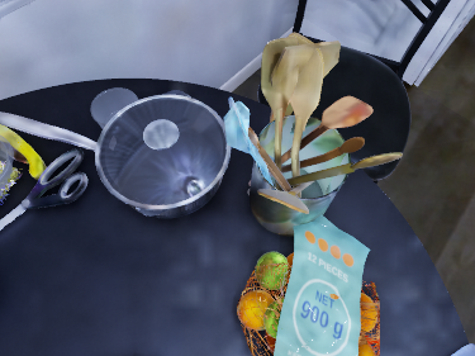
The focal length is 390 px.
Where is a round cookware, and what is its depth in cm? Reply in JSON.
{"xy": [166, 166], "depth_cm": 55.8}
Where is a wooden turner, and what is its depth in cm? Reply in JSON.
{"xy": [314, 69], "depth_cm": 49.9}
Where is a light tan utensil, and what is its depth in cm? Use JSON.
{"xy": [284, 94], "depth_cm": 52.5}
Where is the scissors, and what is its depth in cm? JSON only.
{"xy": [56, 199], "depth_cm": 61.0}
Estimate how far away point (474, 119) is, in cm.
173.3
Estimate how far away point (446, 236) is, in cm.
143.3
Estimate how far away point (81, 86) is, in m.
0.742
